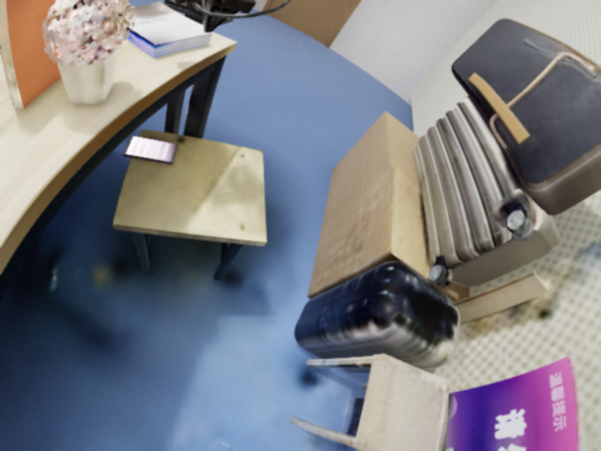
Which of the two, the phone @ (139,147) or the point at (230,0), is further from the camera? Use a full sentence.
=> Of the phone @ (139,147) and the point at (230,0), the more distant from the viewpoint is the phone @ (139,147).
whats closer to the camera the stool @ (170,197) or the potted pink flower @ (93,34)
Use a full sentence.
=> Weighing the stool @ (170,197) against the potted pink flower @ (93,34) for camera distance, the nearer is the potted pink flower.
Of the two, the point at (171,146) and the point at (146,224), which one is farther back? Use a full sentence.
=> Checking the point at (171,146) against the point at (146,224), the farther from the camera turns out to be the point at (171,146).
Camera-wise, the point at (151,186) or the point at (220,2), which is closer? Use a full sentence.
=> Comparing how far the point at (151,186) and the point at (220,2) are from the camera, the nearer is the point at (220,2).
Can you tell how far the point at (181,164) is from the camera (millimetres)? Use a full sentence.
=> The camera is separated from the point at (181,164) by 634 mm.
Measure the point at (202,208) to the stool @ (170,197), straight line. [millimetres] Use a full sentence.
=> The straight-line distance between the point at (202,208) and the stool @ (170,197) is 84 mm.
How far is the point at (202,208) from where the picture was taken (millimetres)? Use a full sentence.
=> The distance from the camera to the point at (202,208) comes out to 609 mm.
